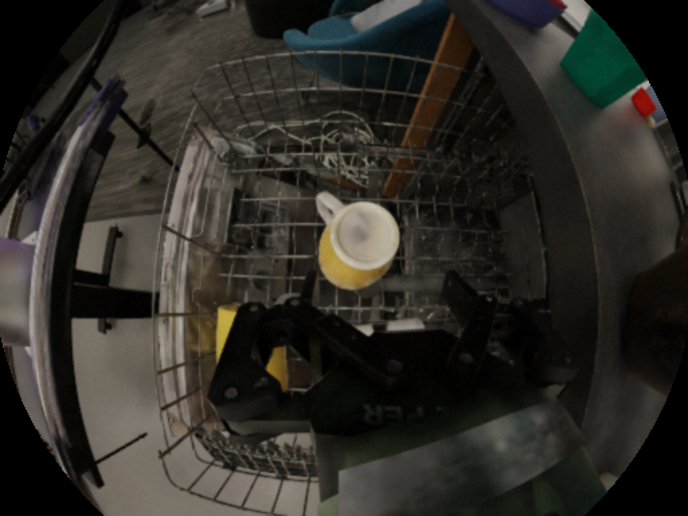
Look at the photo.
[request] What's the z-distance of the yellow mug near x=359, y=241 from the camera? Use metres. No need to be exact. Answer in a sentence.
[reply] The camera sees the yellow mug near x=359, y=241 at a depth of 0.21 m.
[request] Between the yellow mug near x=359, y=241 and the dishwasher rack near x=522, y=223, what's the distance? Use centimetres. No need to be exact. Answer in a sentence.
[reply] The 3D distance between the yellow mug near x=359, y=241 and the dishwasher rack near x=522, y=223 comes to 29 cm.
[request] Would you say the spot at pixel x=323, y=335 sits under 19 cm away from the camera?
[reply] yes
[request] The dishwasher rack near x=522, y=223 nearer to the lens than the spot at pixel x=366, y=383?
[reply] no
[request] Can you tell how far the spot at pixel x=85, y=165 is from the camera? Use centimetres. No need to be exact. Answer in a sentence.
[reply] In this image, the depth of the spot at pixel x=85, y=165 is roughly 17 cm.
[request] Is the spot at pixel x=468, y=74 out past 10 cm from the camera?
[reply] yes
